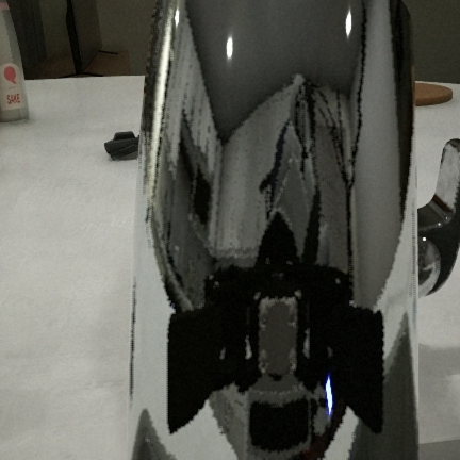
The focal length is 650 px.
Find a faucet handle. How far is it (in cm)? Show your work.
Pixel: (433, 259)
Opposite edges: (427, 295), (454, 138)
Size in the image = √((454 - 427)² + (295 - 138)²) = 159 px
Physical size ≈ 7.7 cm
Distance = focal length · physical size / size in the image = 650 · 7.7 / 159 = 31.5 cm
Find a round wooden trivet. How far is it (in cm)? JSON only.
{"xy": [429, 96], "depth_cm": 102.4}
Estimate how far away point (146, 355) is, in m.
0.072
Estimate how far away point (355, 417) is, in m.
0.067
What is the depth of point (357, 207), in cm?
6.5
